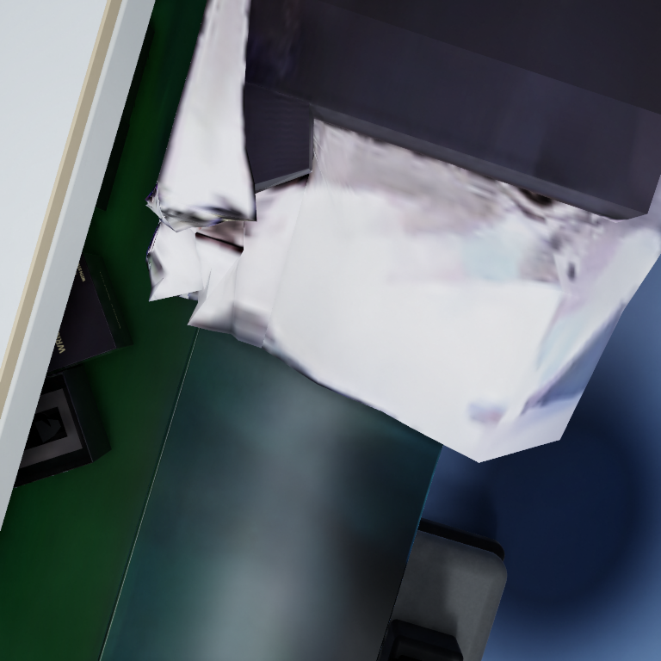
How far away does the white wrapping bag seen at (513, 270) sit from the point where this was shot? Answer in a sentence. Along the camera's viewing axis, the white wrapping bag seen at (513, 270) is 28.7in out.
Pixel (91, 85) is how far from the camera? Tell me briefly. The image puts pixel (91, 85) at a depth of 13.6in.
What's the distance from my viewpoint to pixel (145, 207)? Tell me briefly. Pixel (145, 207) has a depth from the camera of 30.9in.
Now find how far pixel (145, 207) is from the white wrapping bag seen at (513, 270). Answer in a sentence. Taking depth into account, the white wrapping bag seen at (513, 270) and pixel (145, 207) are 14.9in apart.
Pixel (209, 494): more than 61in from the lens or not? no
